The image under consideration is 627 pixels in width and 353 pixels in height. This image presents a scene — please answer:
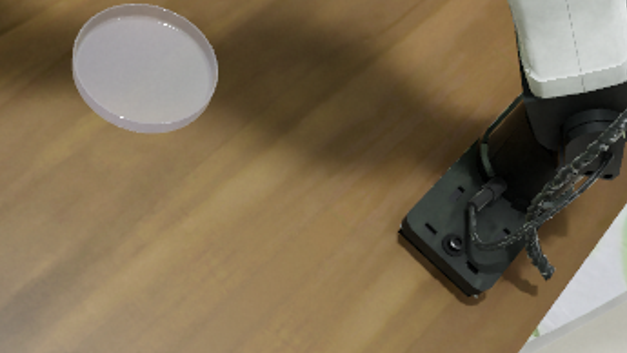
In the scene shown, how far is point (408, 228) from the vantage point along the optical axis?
545mm

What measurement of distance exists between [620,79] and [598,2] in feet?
0.183

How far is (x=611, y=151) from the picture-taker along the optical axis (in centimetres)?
48.5

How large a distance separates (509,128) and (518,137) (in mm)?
12

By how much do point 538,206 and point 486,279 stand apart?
69 millimetres

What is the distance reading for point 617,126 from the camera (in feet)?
1.425

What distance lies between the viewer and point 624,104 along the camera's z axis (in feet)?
1.540

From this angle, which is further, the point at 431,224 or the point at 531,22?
the point at 431,224

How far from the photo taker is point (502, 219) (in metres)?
0.568

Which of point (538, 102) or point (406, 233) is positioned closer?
point (538, 102)

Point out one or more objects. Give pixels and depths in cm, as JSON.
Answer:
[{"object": "petri dish lid", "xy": [166, 91], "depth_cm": 56.4}]

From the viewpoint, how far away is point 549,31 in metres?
0.426

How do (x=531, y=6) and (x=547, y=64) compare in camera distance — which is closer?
(x=531, y=6)

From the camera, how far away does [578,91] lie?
45.8 cm

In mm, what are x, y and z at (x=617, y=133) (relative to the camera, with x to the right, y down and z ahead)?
(151, -21, 436)

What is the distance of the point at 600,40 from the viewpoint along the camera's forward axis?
0.430 m

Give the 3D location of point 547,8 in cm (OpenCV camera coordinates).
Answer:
(11.0, -7.9, 41.3)

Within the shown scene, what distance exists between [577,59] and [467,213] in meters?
0.151
